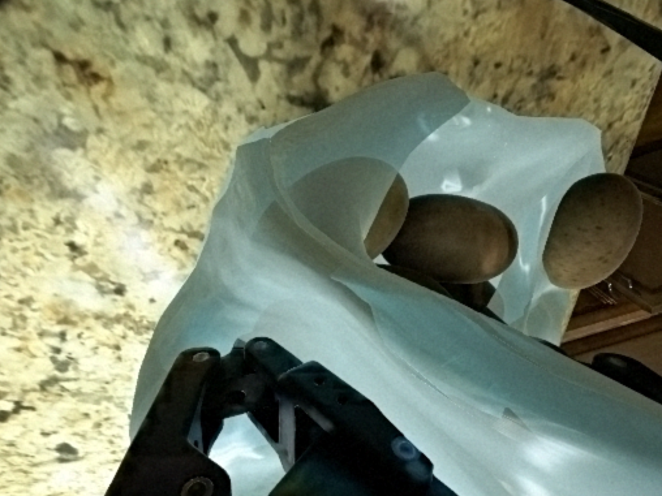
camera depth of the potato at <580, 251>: 17.6 centimeters.
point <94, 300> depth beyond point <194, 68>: 5.2 centimeters.
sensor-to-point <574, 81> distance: 15.5 centimeters.
